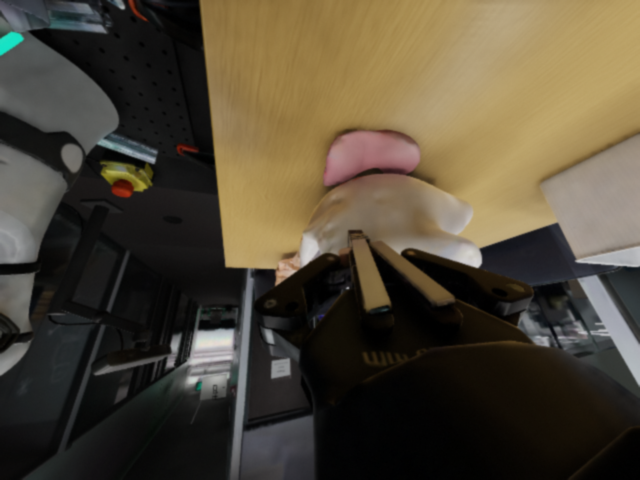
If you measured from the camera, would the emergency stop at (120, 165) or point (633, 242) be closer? point (633, 242)
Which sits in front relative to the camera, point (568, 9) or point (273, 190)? point (568, 9)
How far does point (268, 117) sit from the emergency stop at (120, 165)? 41.1 centimetres
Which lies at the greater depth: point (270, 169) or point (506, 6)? point (270, 169)
